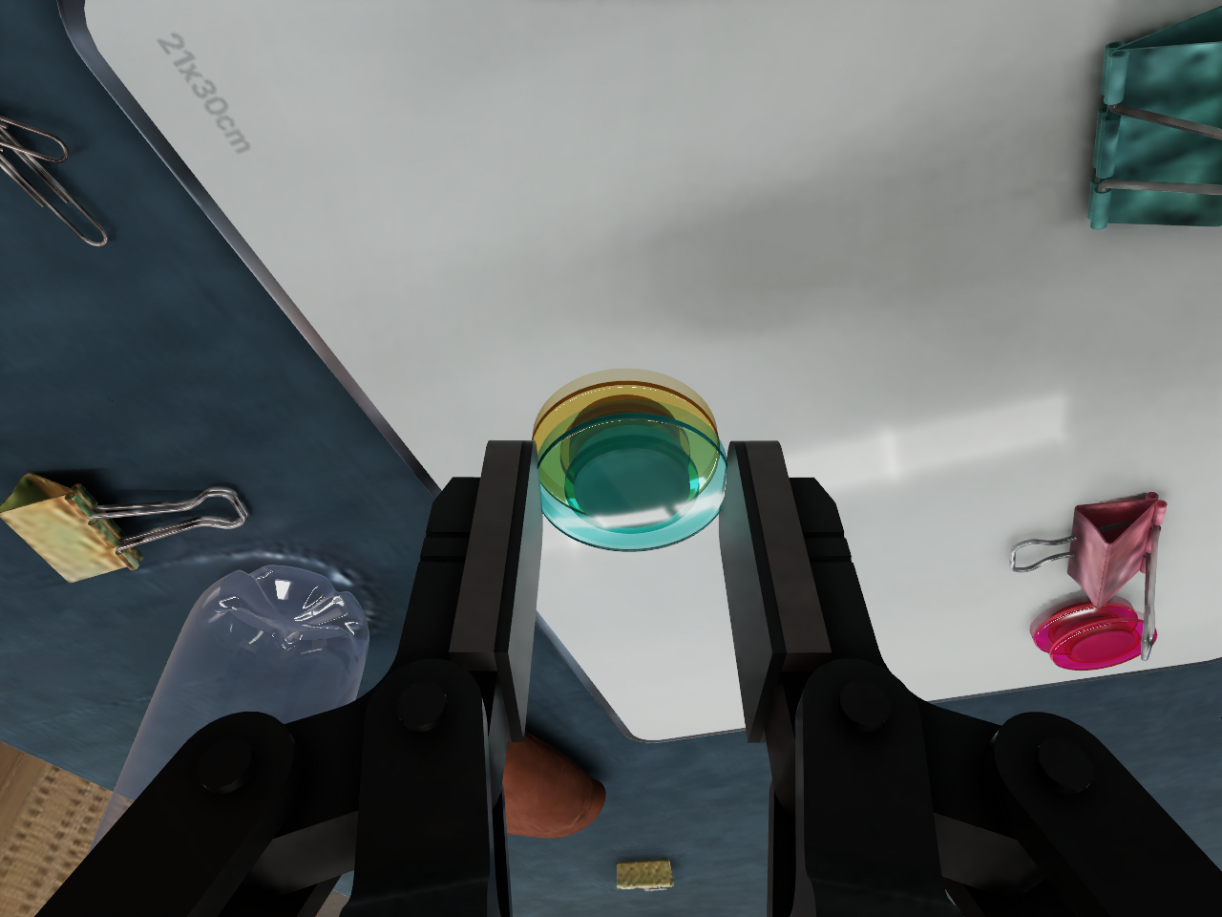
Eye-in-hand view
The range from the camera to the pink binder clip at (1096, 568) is 21 cm.
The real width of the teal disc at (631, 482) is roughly 3 cm.
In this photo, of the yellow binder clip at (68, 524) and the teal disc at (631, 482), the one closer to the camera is the teal disc.
